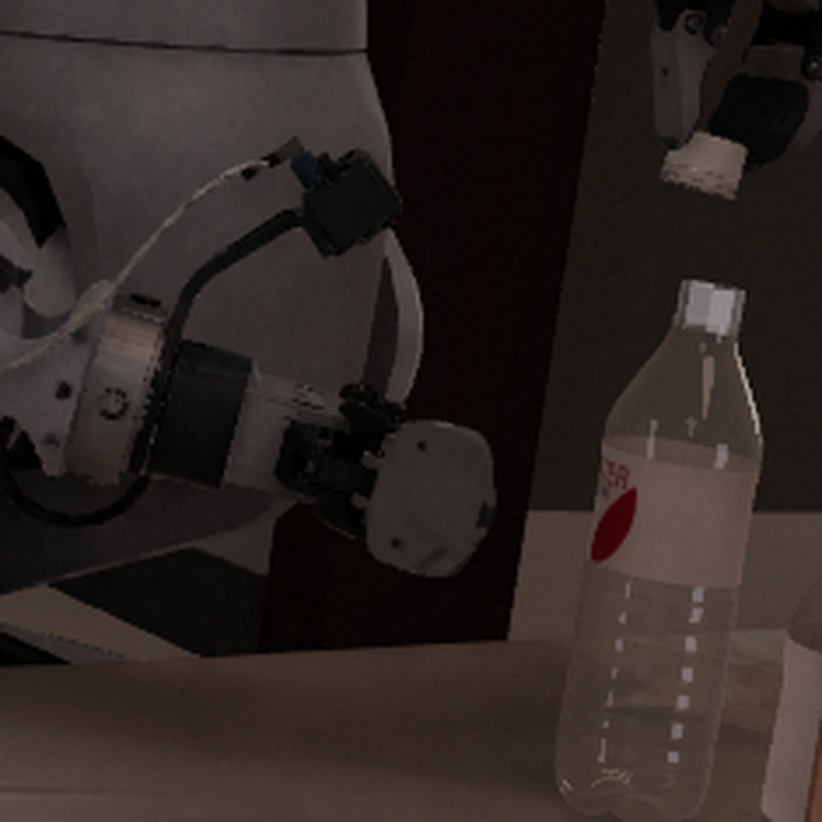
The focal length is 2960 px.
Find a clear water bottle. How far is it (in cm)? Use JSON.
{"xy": [620, 652], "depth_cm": 120.9}
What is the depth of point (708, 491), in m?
1.197
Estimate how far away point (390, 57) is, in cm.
315.3
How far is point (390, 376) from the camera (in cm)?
148.0
